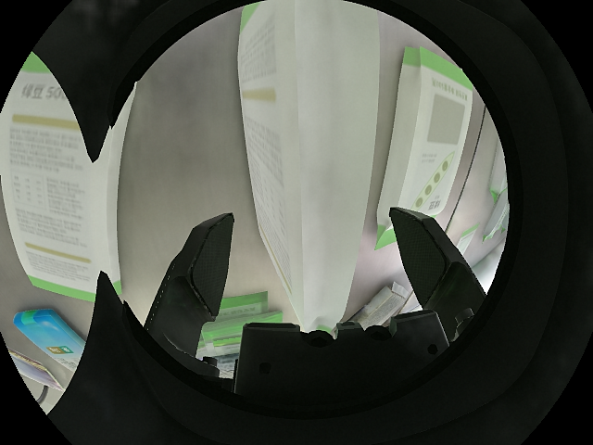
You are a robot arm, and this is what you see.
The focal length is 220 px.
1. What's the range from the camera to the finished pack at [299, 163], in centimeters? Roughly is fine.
Roughly 7 centimeters.
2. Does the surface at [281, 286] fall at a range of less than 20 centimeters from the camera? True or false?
False.
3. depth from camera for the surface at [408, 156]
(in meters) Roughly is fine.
Roughly 0.22 meters.
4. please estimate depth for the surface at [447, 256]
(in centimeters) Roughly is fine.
Roughly 6 centimeters.
